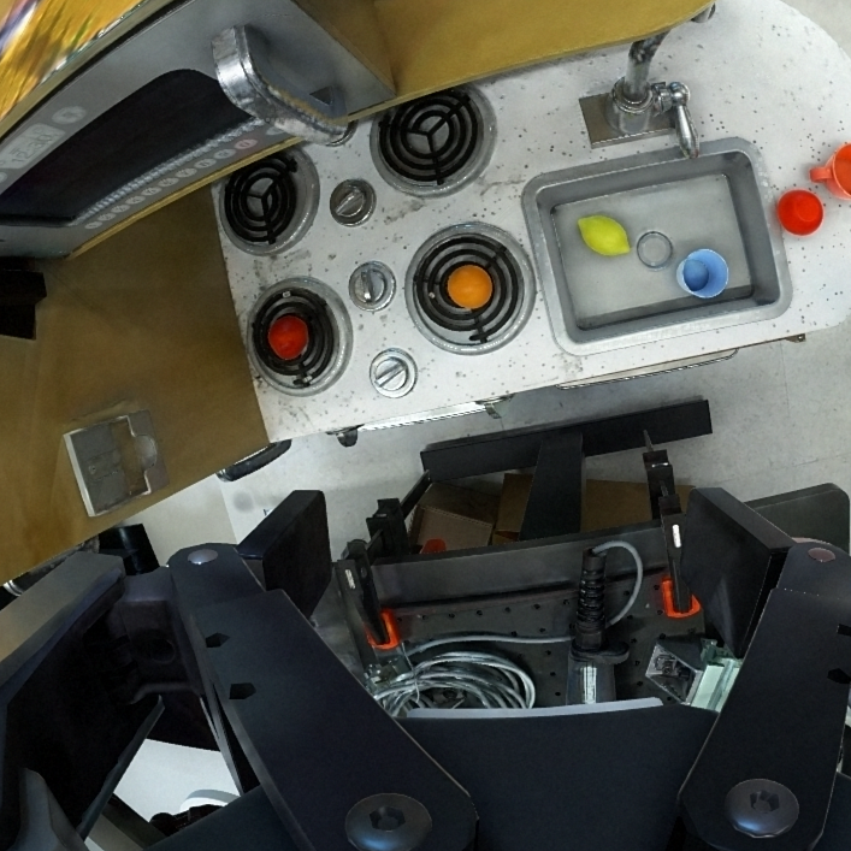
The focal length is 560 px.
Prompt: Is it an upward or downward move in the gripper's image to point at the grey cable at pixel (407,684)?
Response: down

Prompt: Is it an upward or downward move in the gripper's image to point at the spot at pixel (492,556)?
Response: down

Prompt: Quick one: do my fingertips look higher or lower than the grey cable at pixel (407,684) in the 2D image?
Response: higher

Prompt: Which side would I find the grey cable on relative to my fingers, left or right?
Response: left

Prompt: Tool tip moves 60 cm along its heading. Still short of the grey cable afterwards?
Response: no

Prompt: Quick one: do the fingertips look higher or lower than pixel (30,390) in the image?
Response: lower

